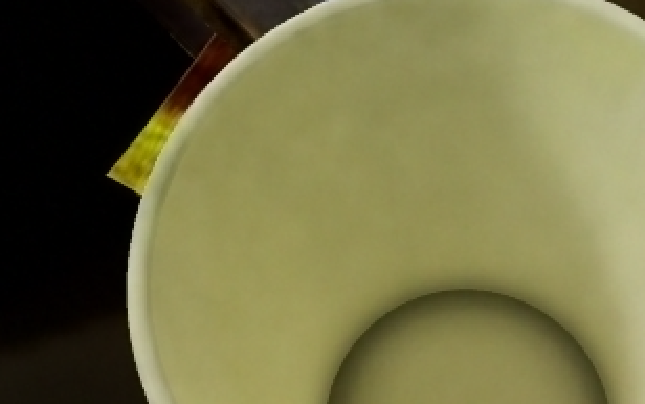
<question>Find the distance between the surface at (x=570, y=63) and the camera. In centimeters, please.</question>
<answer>It's 17.8 cm away.</answer>
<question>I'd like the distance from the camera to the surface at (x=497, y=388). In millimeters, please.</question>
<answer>About 248 mm.</answer>
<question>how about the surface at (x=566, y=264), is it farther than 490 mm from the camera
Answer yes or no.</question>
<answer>No</answer>
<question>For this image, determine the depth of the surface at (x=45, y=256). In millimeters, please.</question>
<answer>Estimated at 615 mm.</answer>
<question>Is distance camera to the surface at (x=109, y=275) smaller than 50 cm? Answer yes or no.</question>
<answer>No</answer>
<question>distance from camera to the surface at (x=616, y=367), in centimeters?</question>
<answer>The depth is 23.3 cm.</answer>
